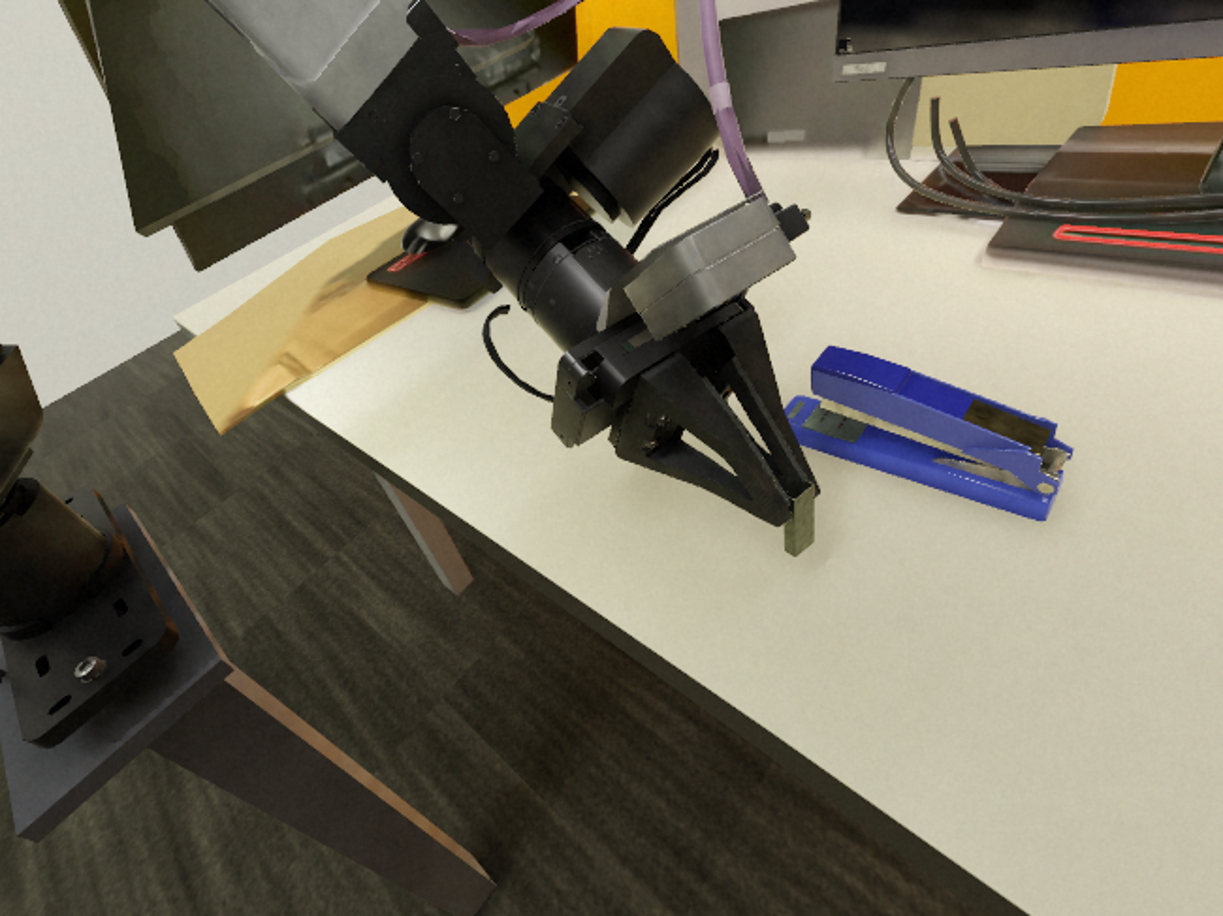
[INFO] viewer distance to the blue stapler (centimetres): 29
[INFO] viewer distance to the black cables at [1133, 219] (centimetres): 36
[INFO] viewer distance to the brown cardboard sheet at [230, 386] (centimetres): 55
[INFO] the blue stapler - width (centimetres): 5
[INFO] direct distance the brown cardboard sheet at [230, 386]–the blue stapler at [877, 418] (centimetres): 54
